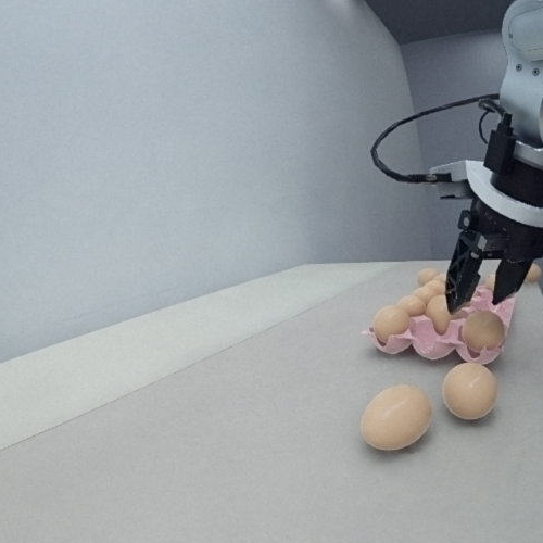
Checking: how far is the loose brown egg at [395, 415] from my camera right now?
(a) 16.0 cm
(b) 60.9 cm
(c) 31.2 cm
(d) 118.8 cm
a
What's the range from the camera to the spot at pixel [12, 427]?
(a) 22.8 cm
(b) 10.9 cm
a
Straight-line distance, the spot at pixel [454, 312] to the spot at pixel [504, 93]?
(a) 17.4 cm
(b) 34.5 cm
a
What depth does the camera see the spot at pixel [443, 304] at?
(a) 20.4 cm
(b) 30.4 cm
b
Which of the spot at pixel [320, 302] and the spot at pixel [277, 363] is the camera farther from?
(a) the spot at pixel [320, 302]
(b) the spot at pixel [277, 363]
a
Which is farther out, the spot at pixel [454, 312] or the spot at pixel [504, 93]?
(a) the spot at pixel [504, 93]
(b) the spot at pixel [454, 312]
b
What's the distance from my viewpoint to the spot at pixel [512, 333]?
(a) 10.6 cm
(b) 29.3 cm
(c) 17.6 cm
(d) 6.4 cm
b
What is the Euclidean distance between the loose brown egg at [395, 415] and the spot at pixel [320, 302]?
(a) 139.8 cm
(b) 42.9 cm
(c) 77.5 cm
b
